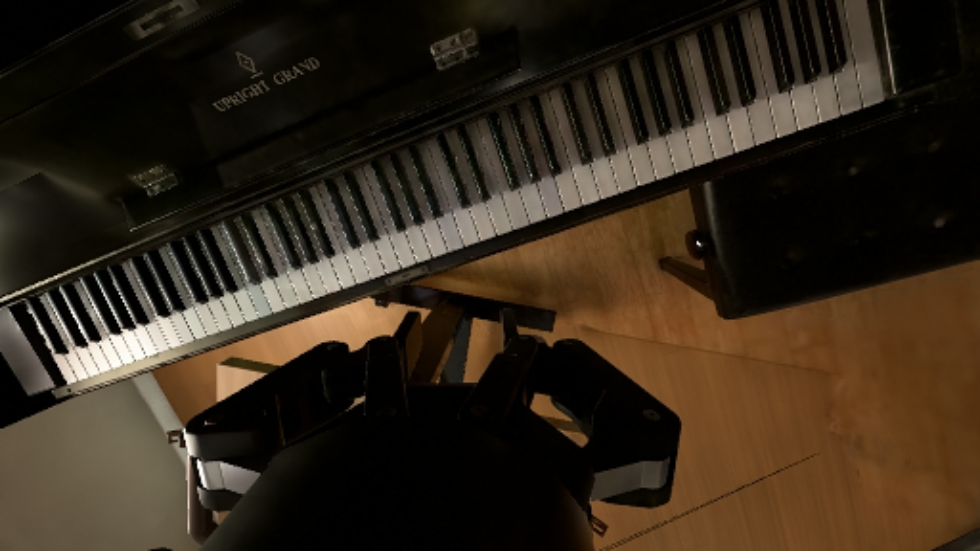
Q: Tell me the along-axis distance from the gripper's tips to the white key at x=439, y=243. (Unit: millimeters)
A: 306 mm along the approach axis.
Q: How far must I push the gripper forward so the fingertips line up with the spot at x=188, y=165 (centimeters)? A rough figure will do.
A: 22 cm.
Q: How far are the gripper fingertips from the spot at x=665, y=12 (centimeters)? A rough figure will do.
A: Approximately 37 cm.
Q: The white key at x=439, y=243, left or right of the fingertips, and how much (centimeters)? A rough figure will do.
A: Roughly 5 cm left for the white key at x=439, y=243.
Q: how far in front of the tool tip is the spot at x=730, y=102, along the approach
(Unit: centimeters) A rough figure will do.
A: Around 27 cm forward.
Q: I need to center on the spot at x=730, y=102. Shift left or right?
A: Right, as far as I can tell.
